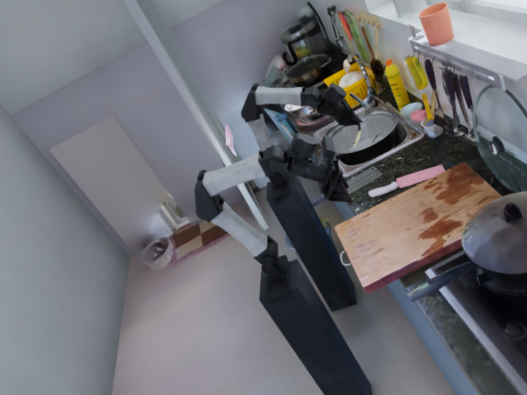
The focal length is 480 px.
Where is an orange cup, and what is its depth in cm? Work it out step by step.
Position in the image: (441, 33)
Edge pixels: (432, 5), (444, 43)
Apparent size = √((444 - 432)² + (43 - 5)²) = 40 px
True size ≈ 13.7 cm
Depth = focal length · true size / apparent size = 480 · 13.7 / 40 = 164.4 cm
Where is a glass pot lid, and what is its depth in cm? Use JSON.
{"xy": [508, 144], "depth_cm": 135.0}
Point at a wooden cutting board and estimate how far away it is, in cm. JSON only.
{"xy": [381, 231], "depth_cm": 155.3}
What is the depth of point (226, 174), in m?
1.38
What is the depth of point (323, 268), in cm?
232.6
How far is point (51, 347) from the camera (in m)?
2.42
